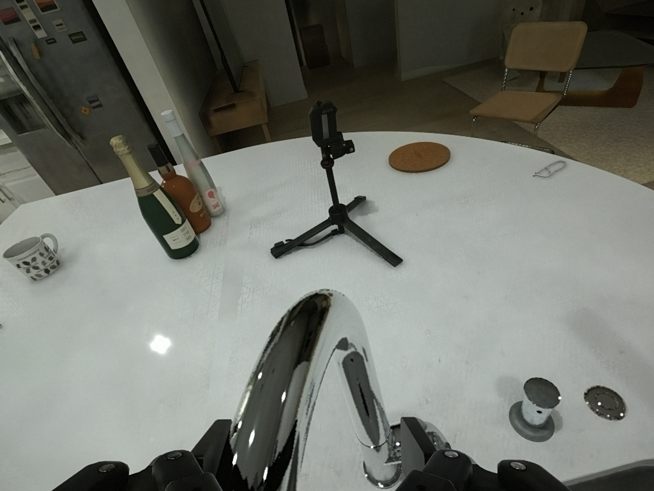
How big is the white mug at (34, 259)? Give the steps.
Actual size ~ 12.7 cm
Edges: (24, 239), (44, 278)
Size in pixels = sqrt((44 - 24)**2 + (278 - 239)**2) = 44 px
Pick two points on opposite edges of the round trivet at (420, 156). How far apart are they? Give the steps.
Actual size ~ 18.0 cm
Edges: (388, 160), (450, 154)
Size in pixels = sqrt((450 - 388)**2 + (160 - 154)**2) = 62 px
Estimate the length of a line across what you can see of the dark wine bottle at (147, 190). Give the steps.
Actual size ~ 31.7 cm
Edges: (114, 137), (188, 256)
Size in pixels = sqrt((188 - 114)**2 + (256 - 137)**2) = 140 px
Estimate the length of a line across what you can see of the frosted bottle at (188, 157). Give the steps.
Actual size ~ 30.5 cm
Edges: (163, 111), (220, 214)
Size in pixels = sqrt((220 - 163)**2 + (214 - 111)**2) = 118 px
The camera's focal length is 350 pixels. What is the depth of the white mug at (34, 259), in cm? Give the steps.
Distance = focal length * actual size / size in pixels = 350 * 12.7 / 44 = 101.0 cm
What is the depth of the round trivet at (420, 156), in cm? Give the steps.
Distance = focal length * actual size / size in pixels = 350 * 18.0 / 62 = 101.6 cm
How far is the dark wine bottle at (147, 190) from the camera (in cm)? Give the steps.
Distance = focal length * actual size / size in pixels = 350 * 31.7 / 140 = 79.2 cm
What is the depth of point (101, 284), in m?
0.891
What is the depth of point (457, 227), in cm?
78.5
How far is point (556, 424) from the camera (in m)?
0.452
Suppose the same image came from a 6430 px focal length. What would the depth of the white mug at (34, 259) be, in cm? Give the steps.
Distance = focal length * actual size / size in pixels = 6430 * 12.7 / 44 = 1855.9 cm
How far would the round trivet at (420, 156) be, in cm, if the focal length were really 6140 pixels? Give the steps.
Distance = focal length * actual size / size in pixels = 6140 * 18.0 / 62 = 1782.6 cm
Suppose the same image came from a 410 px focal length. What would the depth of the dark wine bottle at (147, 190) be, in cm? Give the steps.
Distance = focal length * actual size / size in pixels = 410 * 31.7 / 140 = 92.8 cm
